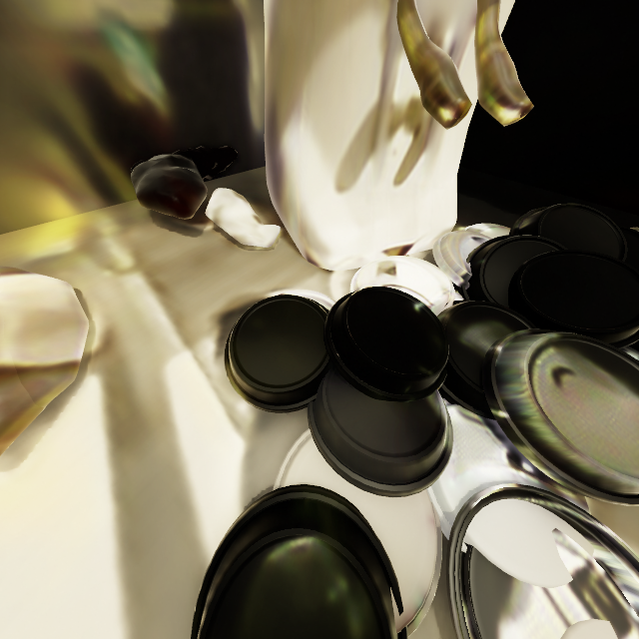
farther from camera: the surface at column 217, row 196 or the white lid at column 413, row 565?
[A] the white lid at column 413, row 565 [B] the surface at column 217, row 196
B
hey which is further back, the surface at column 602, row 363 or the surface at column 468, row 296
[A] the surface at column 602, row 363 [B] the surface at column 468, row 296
B
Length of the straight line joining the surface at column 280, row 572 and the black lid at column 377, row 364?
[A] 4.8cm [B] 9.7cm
B
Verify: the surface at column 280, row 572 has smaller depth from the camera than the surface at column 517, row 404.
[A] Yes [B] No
A
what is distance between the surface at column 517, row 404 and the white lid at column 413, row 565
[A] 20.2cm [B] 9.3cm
B
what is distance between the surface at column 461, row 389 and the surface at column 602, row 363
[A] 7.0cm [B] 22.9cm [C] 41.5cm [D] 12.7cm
A
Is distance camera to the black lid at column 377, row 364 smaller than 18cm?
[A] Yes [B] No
A
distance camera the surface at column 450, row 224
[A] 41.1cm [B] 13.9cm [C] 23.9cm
C
